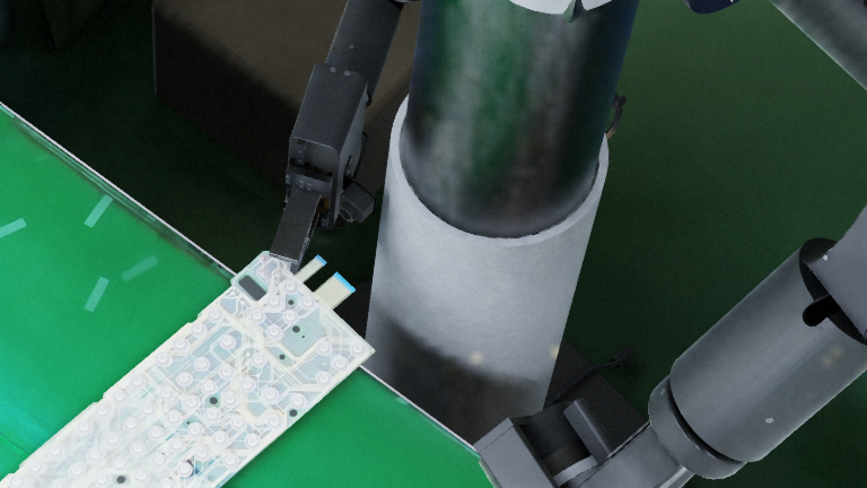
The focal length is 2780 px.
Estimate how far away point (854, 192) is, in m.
3.23
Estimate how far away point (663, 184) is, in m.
3.21
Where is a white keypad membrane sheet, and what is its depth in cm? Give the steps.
Location: (207, 409)
Edge pixels: (149, 355), (244, 465)
Apparent size = sqrt((244 - 149)^2 + (465 - 355)^2) = 145 px
Actual size ≈ 12.1 cm
Depth = focal length * actual size / apparent size = 2780 * 12.1 / 145 = 232.0 cm
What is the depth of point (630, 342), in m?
3.12
